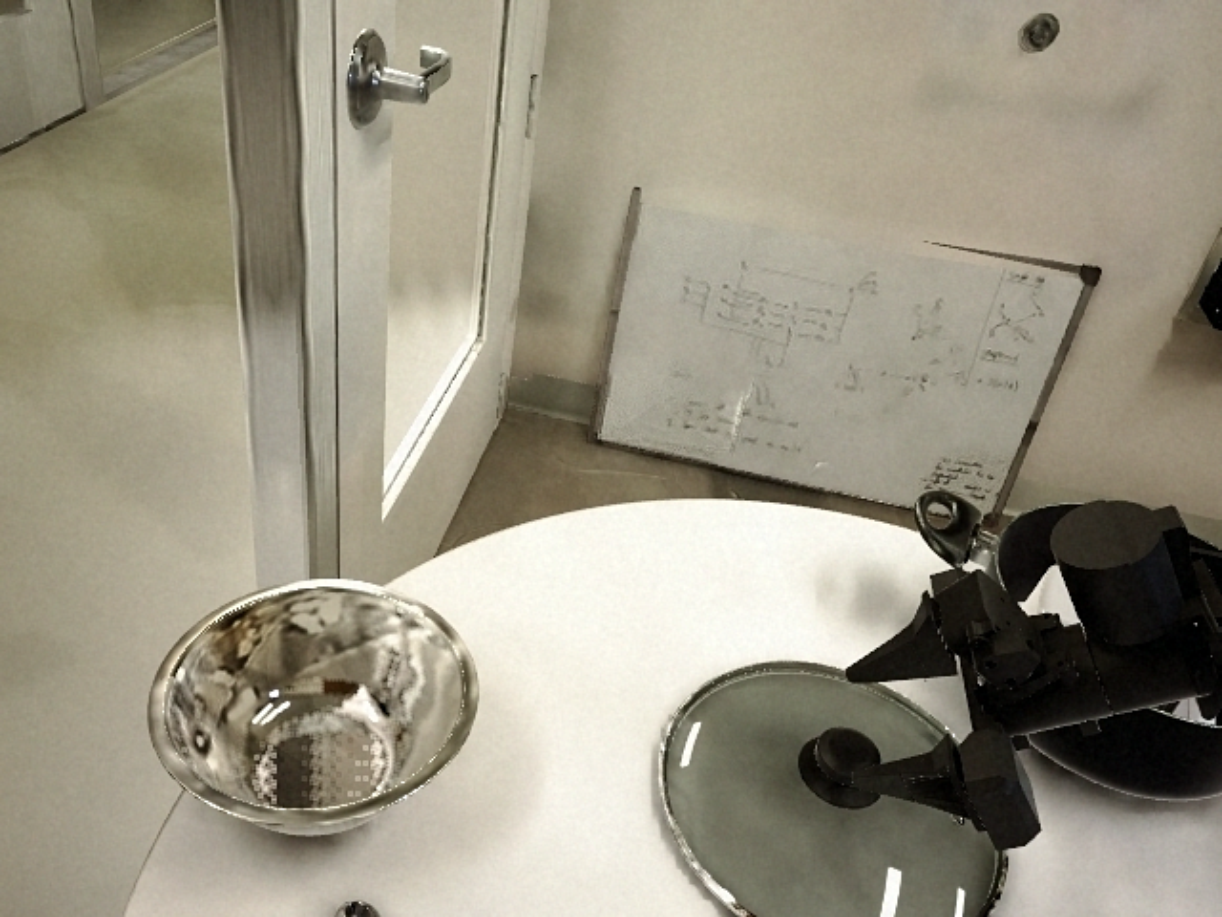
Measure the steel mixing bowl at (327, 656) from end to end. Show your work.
Actual span: about 19.4 cm
Opposite edges: (181, 785), (444, 620)
Apparent span = sqrt((444 - 181)^2 + (785 - 620)^2) = 310 px
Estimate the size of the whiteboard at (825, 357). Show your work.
Actual span: about 90.7 cm
Opposite edges: (609, 318), (1048, 399)
Apparent span = sqrt((1048 - 609)^2 + (399 - 318)^2) = 446 px
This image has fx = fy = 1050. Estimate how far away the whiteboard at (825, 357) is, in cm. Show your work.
Distance = focal length * actual span / apparent span = 1050 * 90.7 / 446 = 213.5 cm
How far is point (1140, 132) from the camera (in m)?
1.843
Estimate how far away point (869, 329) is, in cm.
211.3
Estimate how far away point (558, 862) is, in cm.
67.5
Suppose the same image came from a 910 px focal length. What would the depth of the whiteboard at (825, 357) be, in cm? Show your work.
Distance = focal length * actual span / apparent span = 910 * 90.7 / 446 = 185.1 cm
